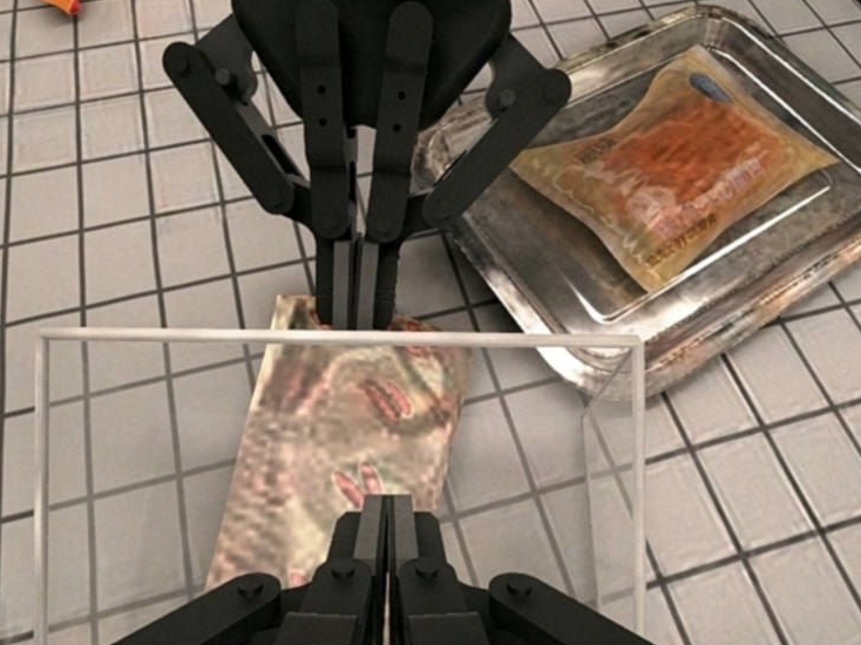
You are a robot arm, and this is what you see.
Measured at the fingertips, my distance to the yellow snack package near (696,130) is twenty-seven centimetres.
To reach the point at (121,60), the hand has to go left.
Measured against the claw, the point at (578,41) lies right.
Ignoring sideways offset, the point at (121,60) is ahead of the fingertips along the tool axis by twenty-two centimetres.
To line up on the point at (578,41), the camera view shows the gripper should go up.
In the gripper's frame, the point at (121,60)'s up/down displacement from the approach line is twenty-one centimetres up.
